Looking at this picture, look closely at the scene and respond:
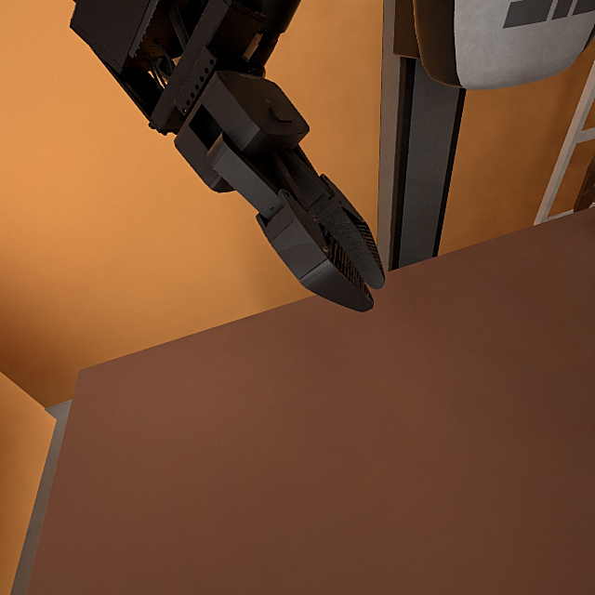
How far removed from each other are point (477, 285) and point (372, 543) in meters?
0.300

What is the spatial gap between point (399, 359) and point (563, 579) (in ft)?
0.605

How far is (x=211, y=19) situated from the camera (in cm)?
19.3

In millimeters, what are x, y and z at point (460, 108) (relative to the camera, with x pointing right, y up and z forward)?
(338, 392, 696)

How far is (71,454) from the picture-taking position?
0.313 meters

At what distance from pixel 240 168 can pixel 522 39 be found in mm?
450

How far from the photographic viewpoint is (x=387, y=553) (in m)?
0.227

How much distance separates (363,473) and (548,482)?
132 millimetres

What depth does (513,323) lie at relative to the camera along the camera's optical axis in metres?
0.355

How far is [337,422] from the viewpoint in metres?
0.300

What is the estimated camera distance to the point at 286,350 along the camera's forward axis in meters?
0.369

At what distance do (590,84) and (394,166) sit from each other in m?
0.752

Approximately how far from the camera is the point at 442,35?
440mm

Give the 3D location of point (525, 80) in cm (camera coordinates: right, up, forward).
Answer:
(31.3, 29.8, 46.1)

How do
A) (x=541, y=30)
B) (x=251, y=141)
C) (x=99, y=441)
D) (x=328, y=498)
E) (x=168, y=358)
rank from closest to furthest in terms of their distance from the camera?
(x=251, y=141)
(x=328, y=498)
(x=99, y=441)
(x=168, y=358)
(x=541, y=30)

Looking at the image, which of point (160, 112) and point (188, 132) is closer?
point (188, 132)

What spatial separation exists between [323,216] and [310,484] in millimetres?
212

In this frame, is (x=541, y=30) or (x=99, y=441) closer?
(x=99, y=441)

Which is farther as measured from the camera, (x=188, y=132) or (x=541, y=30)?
(x=541, y=30)

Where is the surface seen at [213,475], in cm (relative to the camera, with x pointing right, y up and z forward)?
(-7.0, -14.9, 28.1)

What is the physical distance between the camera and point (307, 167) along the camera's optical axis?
0.809 feet

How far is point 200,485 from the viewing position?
276mm

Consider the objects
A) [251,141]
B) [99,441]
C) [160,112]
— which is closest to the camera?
[251,141]
